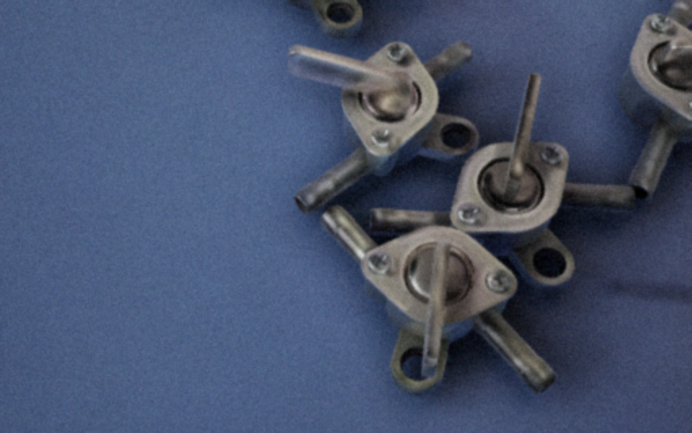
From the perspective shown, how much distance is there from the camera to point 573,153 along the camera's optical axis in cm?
20.4

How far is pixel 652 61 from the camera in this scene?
19.8 centimetres

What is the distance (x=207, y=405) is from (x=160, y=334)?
18 millimetres

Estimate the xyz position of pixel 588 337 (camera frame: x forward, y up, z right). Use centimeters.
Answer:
(18.2, -2.5, 5.0)

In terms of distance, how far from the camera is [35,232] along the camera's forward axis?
19.1 cm

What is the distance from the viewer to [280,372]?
0.177 m

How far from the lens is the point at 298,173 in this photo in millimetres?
200

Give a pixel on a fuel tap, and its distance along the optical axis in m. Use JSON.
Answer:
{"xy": [452, 302], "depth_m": 0.170}

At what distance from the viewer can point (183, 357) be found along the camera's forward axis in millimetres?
178

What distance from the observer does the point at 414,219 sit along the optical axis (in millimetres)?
186

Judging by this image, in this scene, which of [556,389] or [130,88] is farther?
[130,88]

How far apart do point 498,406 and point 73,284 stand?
0.090 m

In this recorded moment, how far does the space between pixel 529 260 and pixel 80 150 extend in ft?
0.337

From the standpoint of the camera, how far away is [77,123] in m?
0.205

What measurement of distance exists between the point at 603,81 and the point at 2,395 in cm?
15.2

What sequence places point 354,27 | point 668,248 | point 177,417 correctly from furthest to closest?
point 354,27 > point 668,248 > point 177,417

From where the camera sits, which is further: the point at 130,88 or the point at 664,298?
the point at 130,88

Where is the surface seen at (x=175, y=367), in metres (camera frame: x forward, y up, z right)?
(0.177, -0.030, -0.034)
